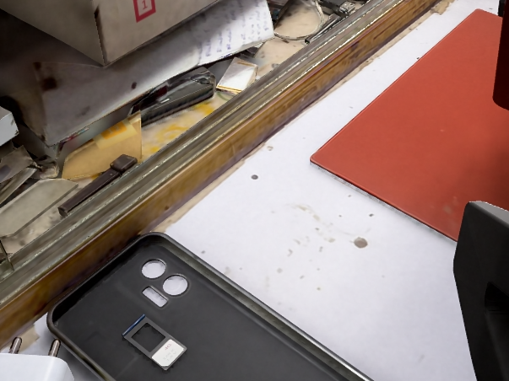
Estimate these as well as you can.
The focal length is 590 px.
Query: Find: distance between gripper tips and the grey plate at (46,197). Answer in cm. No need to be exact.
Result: 27 cm
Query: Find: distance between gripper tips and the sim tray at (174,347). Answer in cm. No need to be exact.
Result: 21 cm
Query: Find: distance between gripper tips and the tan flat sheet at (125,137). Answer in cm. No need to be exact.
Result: 28 cm
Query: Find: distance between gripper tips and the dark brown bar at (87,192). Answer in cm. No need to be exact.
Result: 26 cm
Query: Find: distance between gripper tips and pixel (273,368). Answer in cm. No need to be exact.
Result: 21 cm
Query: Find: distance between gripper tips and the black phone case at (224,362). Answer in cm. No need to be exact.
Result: 21 cm
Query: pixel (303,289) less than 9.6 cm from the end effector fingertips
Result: No
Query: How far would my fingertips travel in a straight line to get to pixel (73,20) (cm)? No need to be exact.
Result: 30 cm
